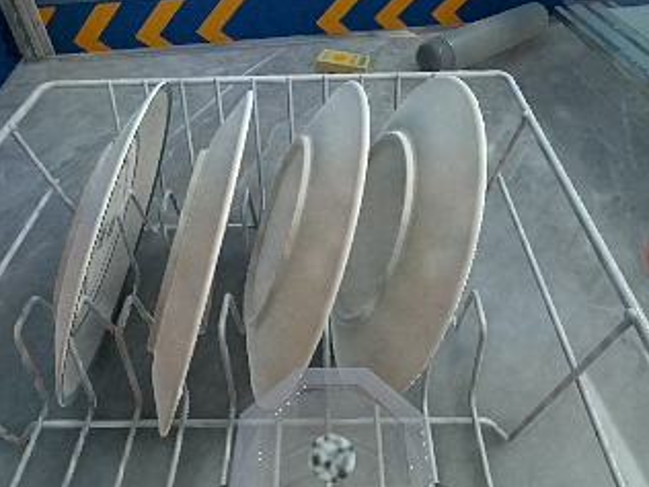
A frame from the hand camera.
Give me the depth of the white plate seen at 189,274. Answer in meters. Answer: 0.204 m or so.
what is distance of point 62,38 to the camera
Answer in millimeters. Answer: The camera is 665 mm from point 62,38.
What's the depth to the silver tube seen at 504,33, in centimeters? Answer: Depth: 57.1 cm.
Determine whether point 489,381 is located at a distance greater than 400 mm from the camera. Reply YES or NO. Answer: NO
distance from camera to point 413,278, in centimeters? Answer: Point 413,278 sits about 22.1 cm away.
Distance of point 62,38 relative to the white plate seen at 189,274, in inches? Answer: Close to 24.5 in.
